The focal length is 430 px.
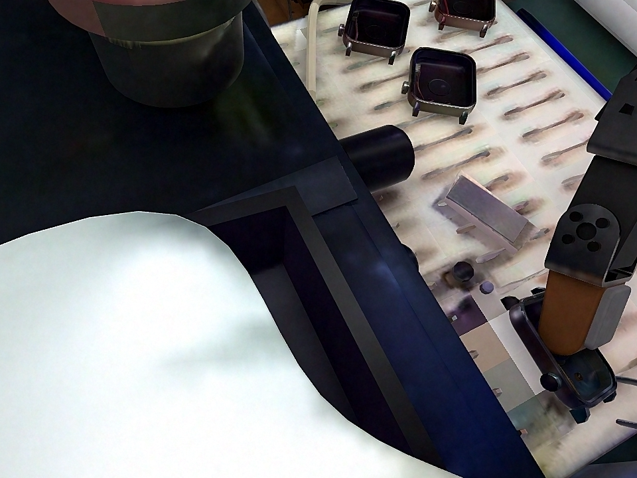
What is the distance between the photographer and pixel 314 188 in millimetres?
139

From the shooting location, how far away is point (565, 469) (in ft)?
0.557

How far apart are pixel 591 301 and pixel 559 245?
0.075ft

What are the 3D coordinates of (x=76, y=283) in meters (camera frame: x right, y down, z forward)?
(-0.034, 0.006, 0.059)

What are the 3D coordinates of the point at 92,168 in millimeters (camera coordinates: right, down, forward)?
(-73, -23, 136)

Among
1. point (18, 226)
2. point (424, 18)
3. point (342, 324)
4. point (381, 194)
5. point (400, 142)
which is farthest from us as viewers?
point (424, 18)

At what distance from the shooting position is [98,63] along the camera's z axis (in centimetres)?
15.6

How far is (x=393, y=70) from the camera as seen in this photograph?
10.13 inches

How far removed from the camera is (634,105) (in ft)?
0.476

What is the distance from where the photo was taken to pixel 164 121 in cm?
14.7

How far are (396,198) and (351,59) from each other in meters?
0.098

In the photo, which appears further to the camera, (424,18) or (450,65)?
(424,18)

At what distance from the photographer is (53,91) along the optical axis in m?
0.148

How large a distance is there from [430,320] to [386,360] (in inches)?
1.55

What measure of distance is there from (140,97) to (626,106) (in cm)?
16.0

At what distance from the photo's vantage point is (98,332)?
0.056 metres

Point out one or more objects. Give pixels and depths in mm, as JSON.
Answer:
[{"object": "watch case", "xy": [586, 385], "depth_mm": 180}, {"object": "small grey block", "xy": [511, 226], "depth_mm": 210}]

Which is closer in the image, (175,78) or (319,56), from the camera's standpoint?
(175,78)
